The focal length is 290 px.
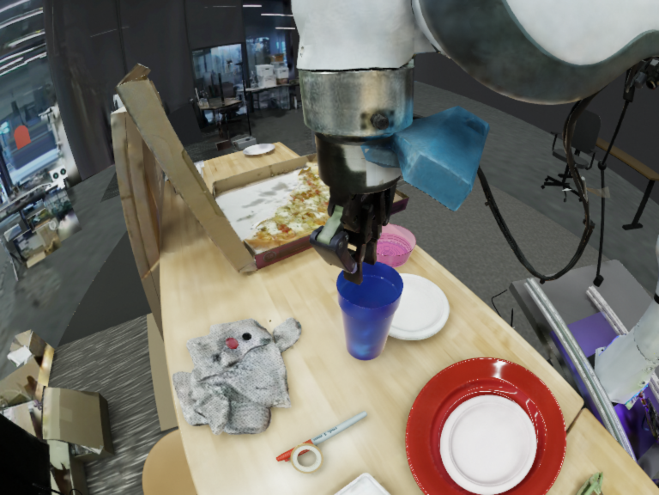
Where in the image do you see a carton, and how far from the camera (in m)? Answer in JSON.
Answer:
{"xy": [82, 427], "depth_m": 0.841}

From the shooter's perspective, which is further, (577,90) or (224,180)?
(224,180)

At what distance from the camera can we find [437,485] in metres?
0.258

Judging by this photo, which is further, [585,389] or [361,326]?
[585,389]

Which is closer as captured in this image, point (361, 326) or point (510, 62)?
point (510, 62)

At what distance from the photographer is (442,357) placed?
434 mm

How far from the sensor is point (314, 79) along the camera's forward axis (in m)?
0.169

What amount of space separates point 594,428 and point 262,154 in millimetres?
1418

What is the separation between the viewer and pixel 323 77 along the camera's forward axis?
164mm

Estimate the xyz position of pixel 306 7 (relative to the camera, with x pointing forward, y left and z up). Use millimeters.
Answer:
(136, 14, 149)

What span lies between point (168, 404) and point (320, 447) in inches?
51.80

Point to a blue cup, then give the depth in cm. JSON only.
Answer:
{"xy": [383, 290], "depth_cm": 42.3}

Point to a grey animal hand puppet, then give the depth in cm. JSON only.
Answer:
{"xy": [247, 361], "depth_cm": 42.0}

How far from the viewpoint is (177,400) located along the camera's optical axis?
380 mm

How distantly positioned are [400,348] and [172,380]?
1.296 ft

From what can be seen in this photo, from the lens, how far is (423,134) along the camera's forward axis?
0.178 m

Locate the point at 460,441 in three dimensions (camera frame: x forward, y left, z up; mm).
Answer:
(312, -182, -270)

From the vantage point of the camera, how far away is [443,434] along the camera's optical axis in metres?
0.314

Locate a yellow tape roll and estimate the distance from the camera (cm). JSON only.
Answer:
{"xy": [317, 466], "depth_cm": 29.8}

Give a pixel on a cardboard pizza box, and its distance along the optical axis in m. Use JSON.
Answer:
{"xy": [142, 105], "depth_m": 0.327}

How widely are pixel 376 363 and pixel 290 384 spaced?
0.140 metres

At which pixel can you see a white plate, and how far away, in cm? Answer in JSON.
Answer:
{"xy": [478, 458], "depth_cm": 28.5}

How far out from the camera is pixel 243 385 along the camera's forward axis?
1.245 ft
